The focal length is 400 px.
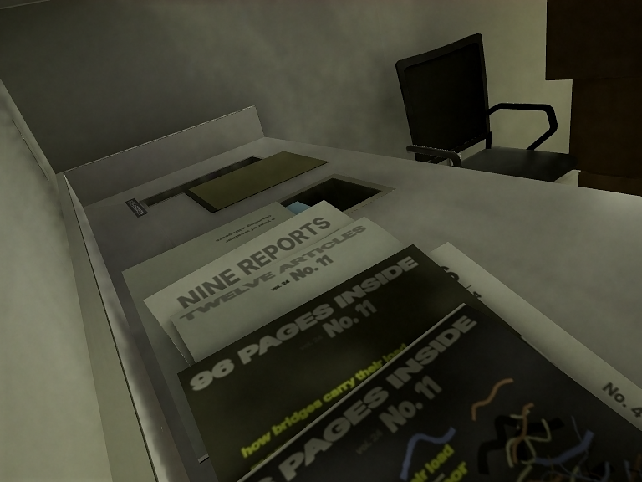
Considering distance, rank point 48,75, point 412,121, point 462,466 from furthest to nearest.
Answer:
point 412,121 → point 48,75 → point 462,466

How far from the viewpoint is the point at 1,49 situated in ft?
3.092

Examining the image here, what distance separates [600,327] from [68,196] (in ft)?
2.897

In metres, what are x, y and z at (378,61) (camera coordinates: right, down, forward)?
(0.217, -0.681, 1.530)

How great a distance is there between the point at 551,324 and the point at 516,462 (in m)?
0.109

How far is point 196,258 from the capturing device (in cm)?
45.9

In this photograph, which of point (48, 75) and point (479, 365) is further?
point (48, 75)

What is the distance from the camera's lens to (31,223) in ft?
1.184

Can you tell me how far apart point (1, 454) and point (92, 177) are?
1135 mm

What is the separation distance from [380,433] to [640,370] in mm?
217

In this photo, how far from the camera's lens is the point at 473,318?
0.271 metres

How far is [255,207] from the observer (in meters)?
0.782

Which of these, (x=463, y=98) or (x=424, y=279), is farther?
(x=463, y=98)

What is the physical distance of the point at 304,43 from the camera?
134.8cm

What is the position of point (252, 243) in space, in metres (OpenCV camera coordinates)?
(-0.067, 0.003, 0.389)

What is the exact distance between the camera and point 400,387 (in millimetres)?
239

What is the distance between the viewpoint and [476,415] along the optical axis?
224mm

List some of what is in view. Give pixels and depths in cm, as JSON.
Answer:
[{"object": "pale grey magazine", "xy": [231, 264], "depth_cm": 36.9}, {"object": "office chair", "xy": [427, 77], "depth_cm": 153.2}, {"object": "dark magazine", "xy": [250, 381], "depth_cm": 25.9}, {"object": "flat rectangular panel", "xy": [264, 172], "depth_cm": 96.5}]
